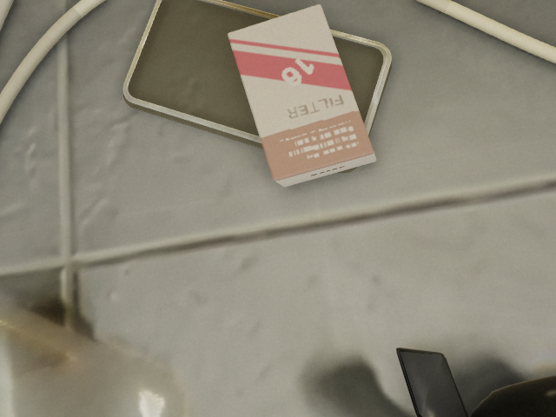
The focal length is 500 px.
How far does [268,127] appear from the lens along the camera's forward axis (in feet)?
0.917

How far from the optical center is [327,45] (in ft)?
0.946

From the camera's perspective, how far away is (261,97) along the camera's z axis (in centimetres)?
28.5

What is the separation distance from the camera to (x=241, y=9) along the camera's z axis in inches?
13.13

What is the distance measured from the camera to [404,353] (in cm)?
22.3

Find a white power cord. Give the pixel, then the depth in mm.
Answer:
[56, 32], 343 mm

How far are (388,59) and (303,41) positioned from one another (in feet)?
0.185

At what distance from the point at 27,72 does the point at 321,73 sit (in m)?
0.201

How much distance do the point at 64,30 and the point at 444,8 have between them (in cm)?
25.5

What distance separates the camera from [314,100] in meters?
0.280

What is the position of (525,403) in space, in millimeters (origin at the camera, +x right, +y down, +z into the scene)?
(108, 85, 212)

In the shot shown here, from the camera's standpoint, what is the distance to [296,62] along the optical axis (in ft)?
0.945

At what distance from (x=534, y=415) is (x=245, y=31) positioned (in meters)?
0.249

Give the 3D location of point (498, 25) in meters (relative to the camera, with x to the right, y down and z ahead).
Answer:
(0.137, -0.114, 0.303)

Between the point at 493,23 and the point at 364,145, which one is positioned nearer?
the point at 364,145

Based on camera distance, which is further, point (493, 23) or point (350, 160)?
point (493, 23)

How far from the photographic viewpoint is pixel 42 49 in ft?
1.120

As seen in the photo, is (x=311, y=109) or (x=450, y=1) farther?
(x=450, y=1)
